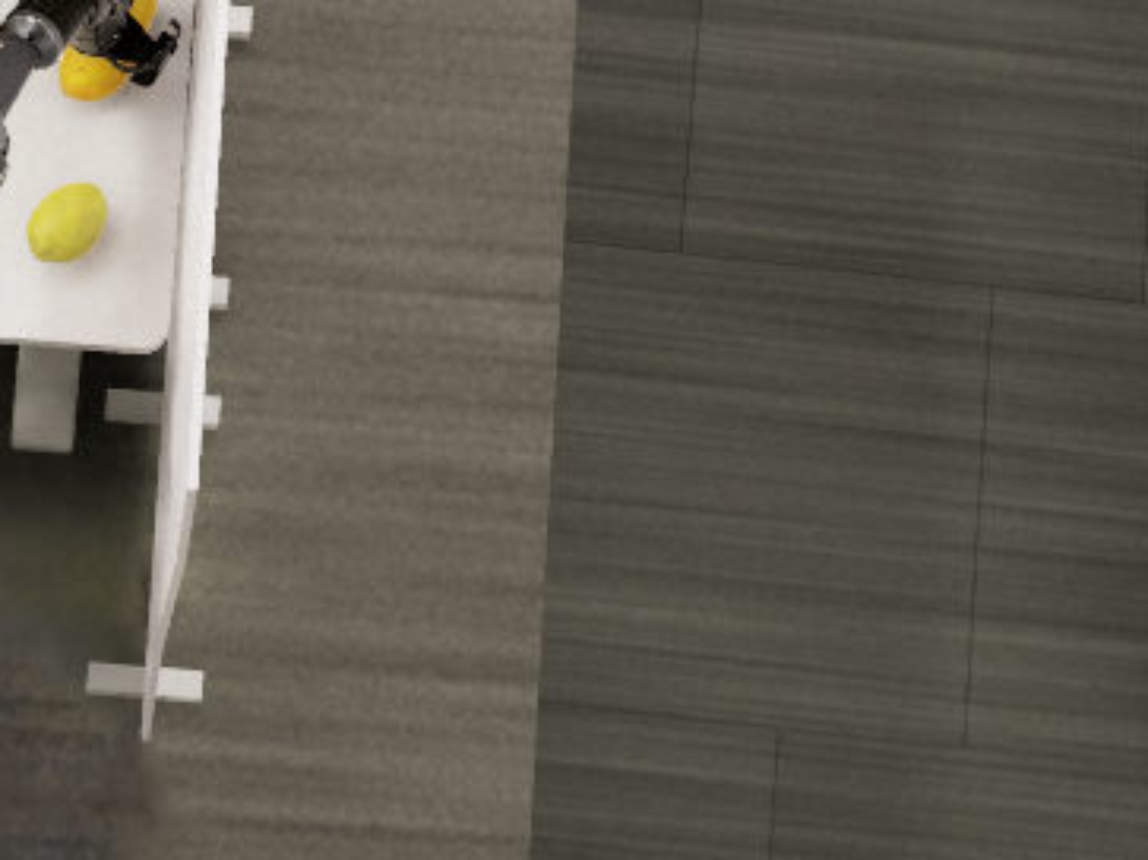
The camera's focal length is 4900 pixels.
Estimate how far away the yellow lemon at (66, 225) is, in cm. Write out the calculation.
Physical size ≈ 7.2 cm
Endpoints: (66, 183), (66, 262)
Size in the image = 262 - 183 = 79 px
Distance from the camera = focal length × physical size / size in the image = 4900 × 7.2 / 79 = 446.6 cm
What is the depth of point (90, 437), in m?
5.20
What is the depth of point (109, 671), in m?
5.10
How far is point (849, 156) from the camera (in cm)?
530.9
